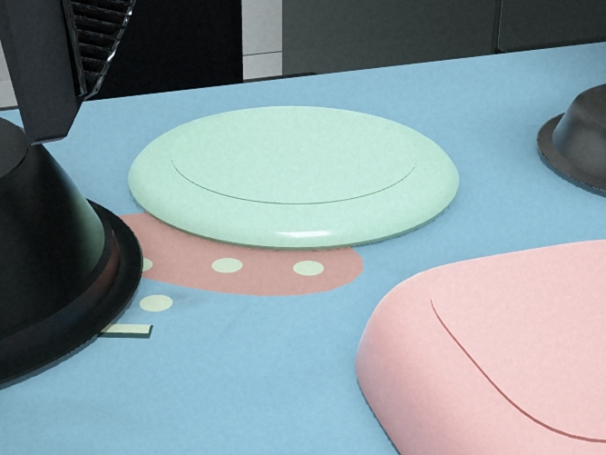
- I want the one farther from the camera, the spot at pixel [37, 225] or the green plate located at [307, 186].
A: the spot at pixel [37, 225]
B: the green plate located at [307, 186]
- B: the green plate located at [307, 186]
- By what amount is the spot at pixel [220, 17] deeper than the spot at pixel [62, 83]?
A: 58.9 in
B: 34.7 in
C: 20.4 in
- C: 20.4 in
- I'd like the distance from the camera to the spot at pixel [528, 391].
A: 5.2 in
B: 10.7 in
- B: 10.7 in
- Please tell me the depth of the spot at pixel [472, 376] as seen from the camera.
A: 5.9 in
B: 11.0 in
C: 20.6 in
- B: 11.0 in
- Find the distance between the spot at pixel [62, 83] and the green plate located at [307, 186].
A: 2.7 in
B: 5.7 in
- B: 5.7 in
- What's the distance to the spot at pixel [524, 287] from the camera position?
A: 19.5 in
B: 5.2 in
C: 8.1 in
D: 12.5 in
- D: 12.5 in
- Depth estimate for the spot at pixel [525, 304], please.
A: 3.2 in
B: 23.7 in
C: 12.2 in
D: 6.3 in
- C: 12.2 in
- Not the pixel distance, the real one: how far is the spot at pixel [220, 17] from the spot at pixel [37, 225]?
A: 56.1 in
B: 33.1 in
C: 19.5 in
D: 95.1 in
- C: 19.5 in
